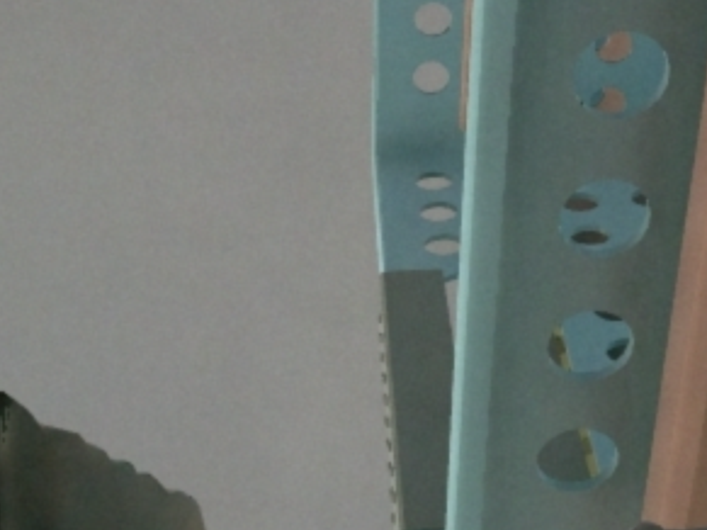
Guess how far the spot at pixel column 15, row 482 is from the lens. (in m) 0.029 m
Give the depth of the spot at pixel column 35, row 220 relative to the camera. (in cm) 62.3 cm
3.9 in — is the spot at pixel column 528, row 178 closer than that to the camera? no
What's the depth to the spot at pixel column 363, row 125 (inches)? 23.6 in
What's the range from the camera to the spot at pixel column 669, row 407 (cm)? 14.4 cm
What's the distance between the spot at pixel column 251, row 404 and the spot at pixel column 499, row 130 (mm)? 576 mm
